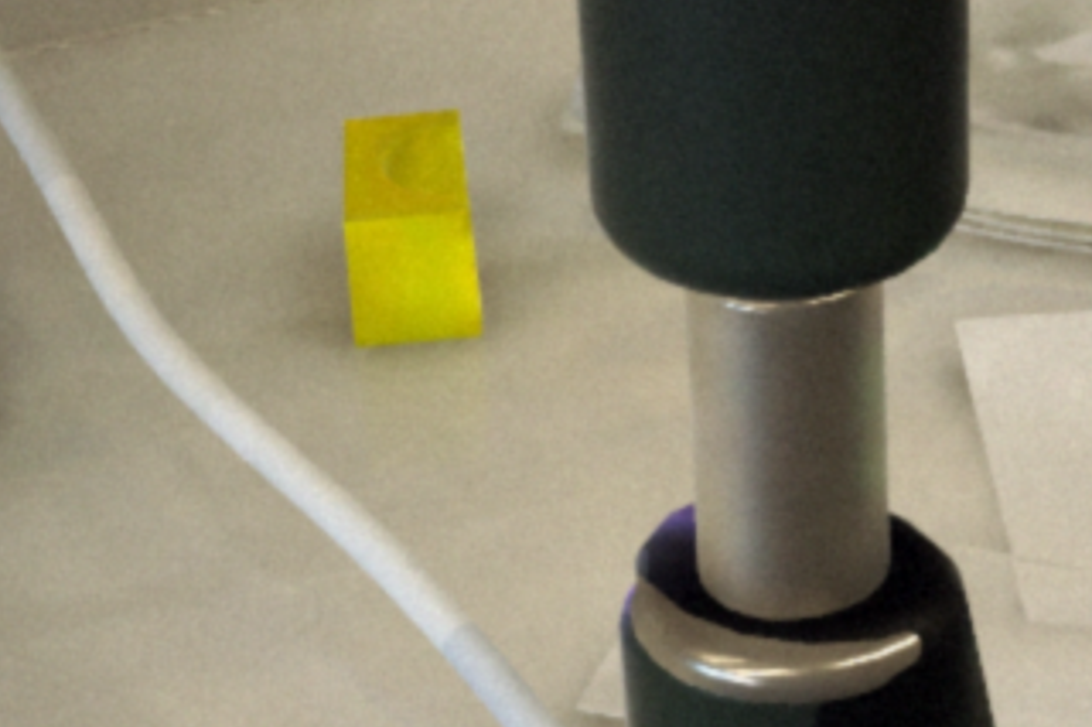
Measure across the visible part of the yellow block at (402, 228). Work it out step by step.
Real size ≈ 2.9 cm
Edge pixels: (344, 234), (470, 222)
Size in the image = √((470 - 344)² + (234 - 222)²) = 127 px
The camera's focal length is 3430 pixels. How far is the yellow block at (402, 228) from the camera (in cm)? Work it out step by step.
Distance from the camera = focal length · real size / size in the image = 3430 · 2.9 / 127 = 78.3 cm
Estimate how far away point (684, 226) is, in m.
0.240
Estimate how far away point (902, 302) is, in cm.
80.9
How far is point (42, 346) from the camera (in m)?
0.799
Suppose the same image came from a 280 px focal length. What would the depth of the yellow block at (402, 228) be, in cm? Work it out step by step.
Distance from the camera = focal length · real size / size in the image = 280 · 2.9 / 127 = 6.4 cm
